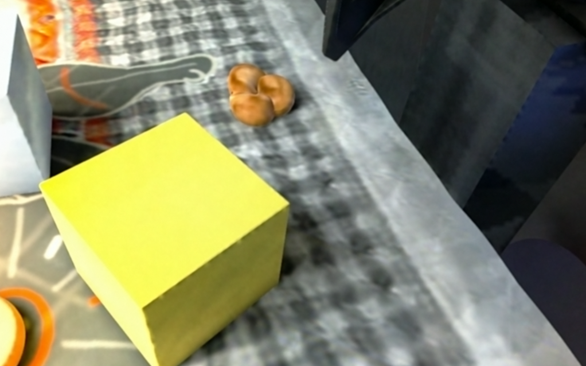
Query: Please tell me the depth of the pretzel cookie at column 269, row 93 as seen from the camera. [millimetres]
Result: 288 mm
Query: Could you check if the yellow cube at column 198, row 230 is closer to the camera than 120 mm?
Result: no
Query: Is pixel column 0, row 233 or is pixel column 523, row 35 the farther one from the camera?
Result: pixel column 523, row 35
